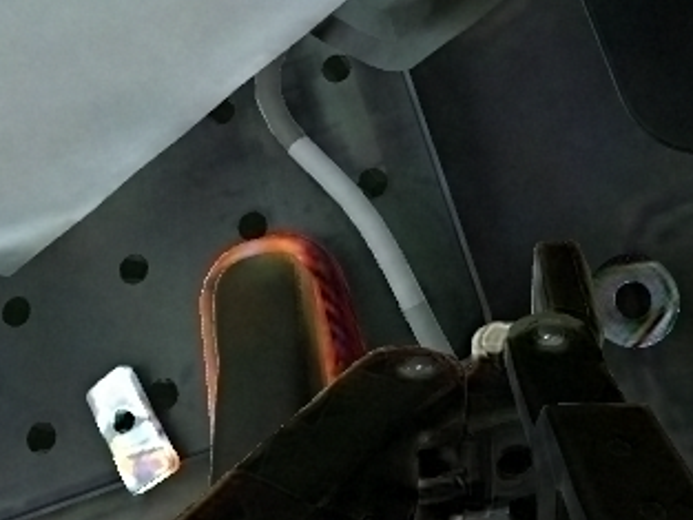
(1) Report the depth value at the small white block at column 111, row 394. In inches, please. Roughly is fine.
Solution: About 7 in.
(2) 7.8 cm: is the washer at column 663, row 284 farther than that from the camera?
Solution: Yes.
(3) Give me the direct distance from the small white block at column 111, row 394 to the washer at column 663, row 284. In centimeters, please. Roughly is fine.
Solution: About 11 cm.
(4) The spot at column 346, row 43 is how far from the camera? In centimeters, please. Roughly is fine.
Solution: About 7 cm.
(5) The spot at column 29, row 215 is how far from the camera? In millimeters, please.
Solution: About 70 mm.
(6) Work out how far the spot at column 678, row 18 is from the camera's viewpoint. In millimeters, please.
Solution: About 183 mm.
